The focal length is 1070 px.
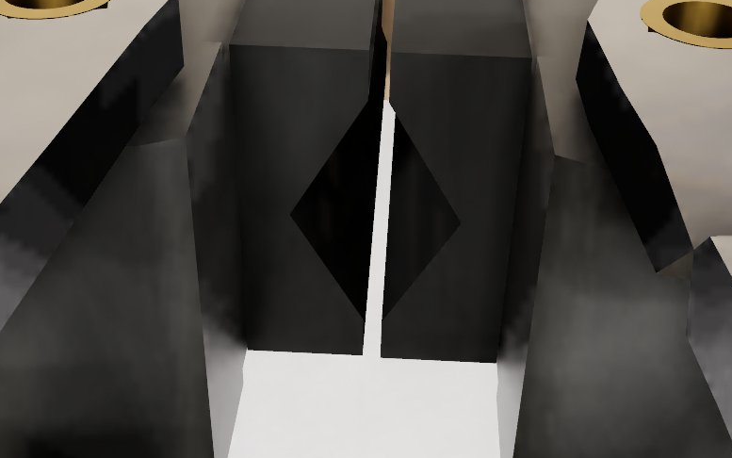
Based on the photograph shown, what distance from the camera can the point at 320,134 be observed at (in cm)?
6.0

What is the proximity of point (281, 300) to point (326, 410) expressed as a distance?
0.092 metres

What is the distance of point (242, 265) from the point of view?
6.6 centimetres

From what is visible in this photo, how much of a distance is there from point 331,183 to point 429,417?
93 mm

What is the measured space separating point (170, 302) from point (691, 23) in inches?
1.09

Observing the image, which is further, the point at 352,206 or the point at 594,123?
the point at 352,206

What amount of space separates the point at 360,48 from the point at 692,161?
2.4 centimetres

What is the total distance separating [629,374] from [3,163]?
0.031 meters

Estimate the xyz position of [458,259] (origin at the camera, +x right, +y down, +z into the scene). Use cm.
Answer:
(0.6, 0.2, 6.4)

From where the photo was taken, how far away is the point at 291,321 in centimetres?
6.8

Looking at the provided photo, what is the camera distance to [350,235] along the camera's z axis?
0.072 meters

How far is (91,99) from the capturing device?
0.041m

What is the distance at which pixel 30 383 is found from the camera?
0.055 m

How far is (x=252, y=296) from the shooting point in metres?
0.067

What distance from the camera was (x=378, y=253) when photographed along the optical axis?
146 mm

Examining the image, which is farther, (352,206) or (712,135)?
(352,206)

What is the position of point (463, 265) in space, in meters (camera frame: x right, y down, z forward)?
(0.006, 0.002, 0.065)

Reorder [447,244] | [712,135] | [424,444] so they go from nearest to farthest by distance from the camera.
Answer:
[712,135] → [447,244] → [424,444]

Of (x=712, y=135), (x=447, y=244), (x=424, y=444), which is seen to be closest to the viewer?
(x=712, y=135)

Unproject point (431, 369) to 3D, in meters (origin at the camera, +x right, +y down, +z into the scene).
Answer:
(0.009, 0.021, 0.155)

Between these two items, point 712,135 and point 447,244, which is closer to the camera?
point 712,135

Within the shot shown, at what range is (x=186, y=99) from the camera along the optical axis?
0.164 ft

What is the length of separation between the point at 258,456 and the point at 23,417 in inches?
4.13
